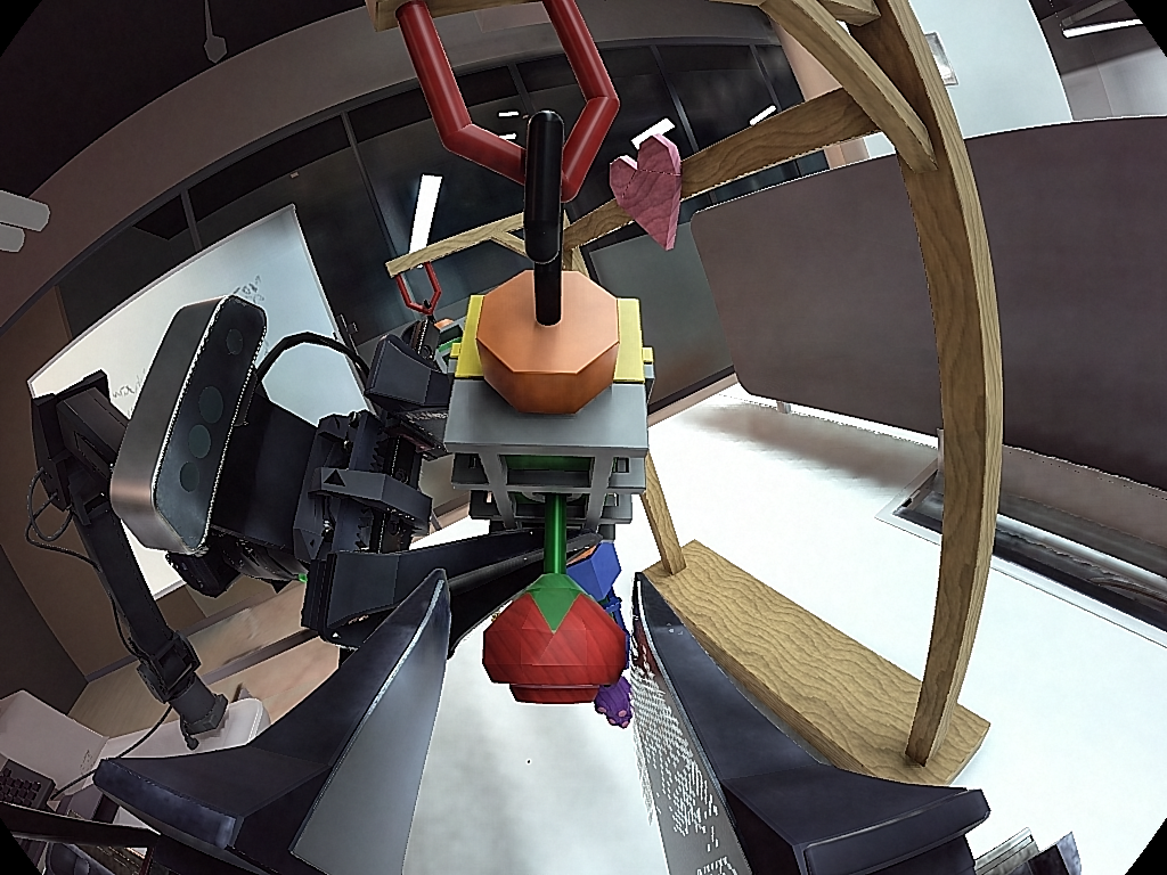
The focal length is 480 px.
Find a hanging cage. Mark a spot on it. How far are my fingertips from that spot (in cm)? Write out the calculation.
Where the fingertips would meet: pixel (535, 594), depth: about 10.7 cm
Hanging cage: pixel (554, 358), depth: about 7.9 cm
Forward = object depth - fingertip depth = 7.9 - 10.7 = -2.8 cm
Right of the fingertips: about 0.6 cm
Down from the fingertips: about -5.0 cm
Straight-line distance = sqrt(forward^2 + right^2 + down^2) = sqrt((-2.8)^2 + 0.6^2 + (-5.0)^2) = 5.8 cm
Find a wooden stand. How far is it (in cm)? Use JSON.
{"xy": [793, 662], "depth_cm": 28.5}
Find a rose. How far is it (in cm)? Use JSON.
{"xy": [529, 647], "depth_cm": 8.5}
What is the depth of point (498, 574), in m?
0.151
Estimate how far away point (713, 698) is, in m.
0.066
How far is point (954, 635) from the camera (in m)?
0.138
